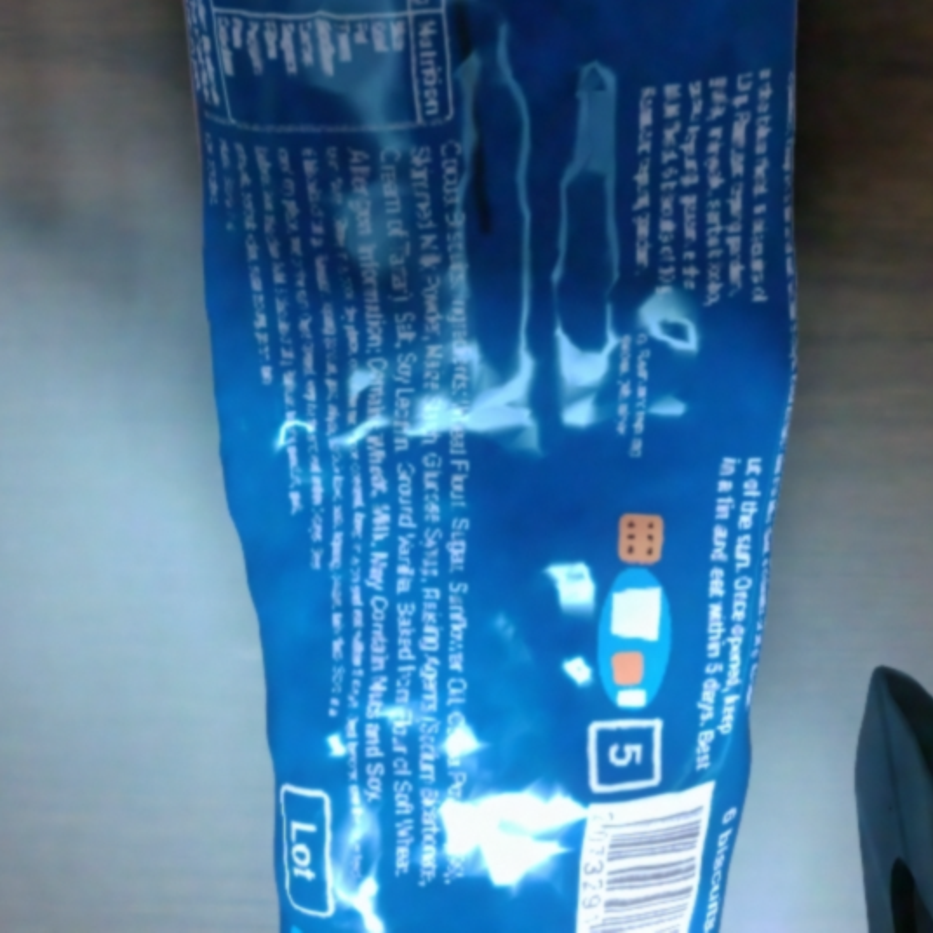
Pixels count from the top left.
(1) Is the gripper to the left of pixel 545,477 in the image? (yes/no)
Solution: yes
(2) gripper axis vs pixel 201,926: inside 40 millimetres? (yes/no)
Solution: no
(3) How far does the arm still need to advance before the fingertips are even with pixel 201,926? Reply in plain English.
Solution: Pixel 201,926 is 28 millimetres ahead.
